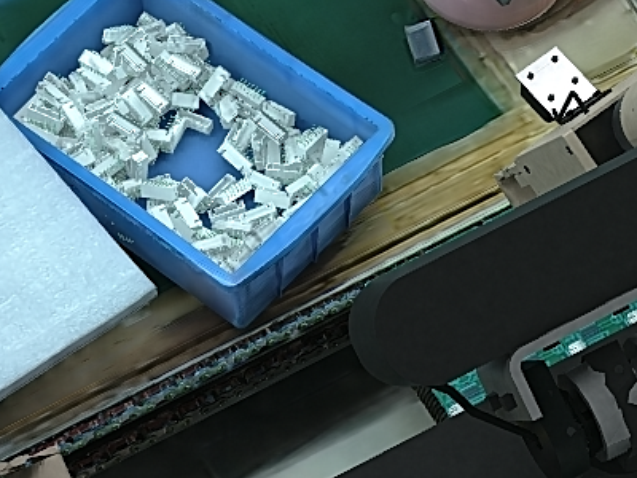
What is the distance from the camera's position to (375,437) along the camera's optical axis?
269.4 cm

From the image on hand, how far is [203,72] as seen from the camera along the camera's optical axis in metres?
2.641

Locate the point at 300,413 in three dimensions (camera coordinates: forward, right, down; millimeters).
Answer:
(2704, -10, 97)

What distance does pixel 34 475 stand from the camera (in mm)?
2386

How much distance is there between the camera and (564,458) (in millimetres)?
1779

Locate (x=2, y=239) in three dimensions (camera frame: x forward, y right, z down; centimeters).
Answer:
(254.7, -16.6, 0.0)

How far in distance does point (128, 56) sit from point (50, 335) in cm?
20.2

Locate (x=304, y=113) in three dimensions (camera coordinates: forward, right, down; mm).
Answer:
(2642, -7, -68)

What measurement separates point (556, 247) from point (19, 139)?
2.765ft

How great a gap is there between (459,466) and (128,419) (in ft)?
2.262

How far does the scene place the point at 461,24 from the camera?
8.807ft

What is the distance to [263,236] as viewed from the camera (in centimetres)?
258.5

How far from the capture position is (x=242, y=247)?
2.601 meters

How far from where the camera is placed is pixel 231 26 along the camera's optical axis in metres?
2.632

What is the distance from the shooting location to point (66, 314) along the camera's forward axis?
2.521 m
